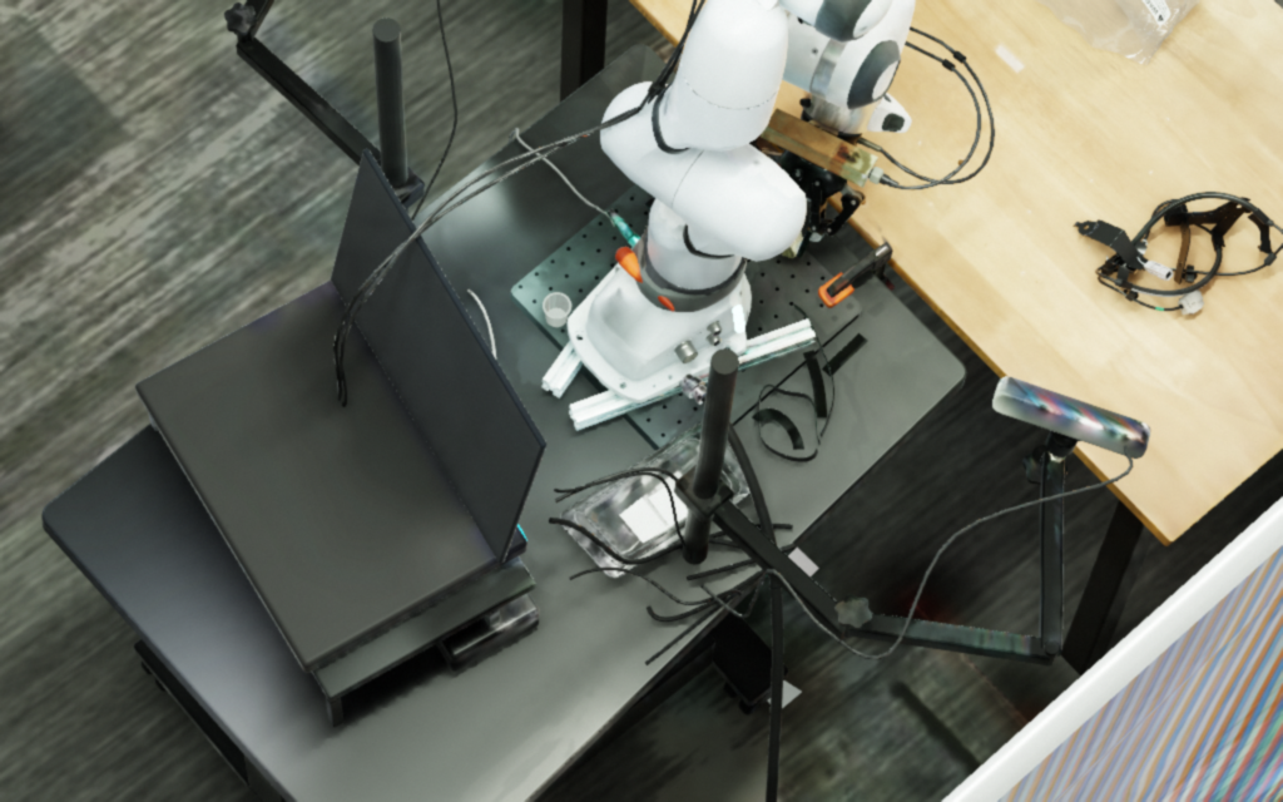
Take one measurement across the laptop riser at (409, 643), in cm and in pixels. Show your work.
Physical size ≈ 27.0 cm
Edge pixels: (325, 698), (526, 568)
Size in the image = √((526 − 325)² + (698 − 568)²) = 239 px
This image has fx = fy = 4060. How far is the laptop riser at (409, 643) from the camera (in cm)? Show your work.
Depth = focal length × physical size ÷ size in the image = 4060 × 27.0 ÷ 239 = 458.7 cm
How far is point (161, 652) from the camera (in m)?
4.66
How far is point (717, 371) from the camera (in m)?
4.22
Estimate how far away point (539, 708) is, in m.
4.65
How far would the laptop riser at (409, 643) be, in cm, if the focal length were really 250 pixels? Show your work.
Depth = focal length × physical size ÷ size in the image = 250 × 27.0 ÷ 239 = 28.2 cm
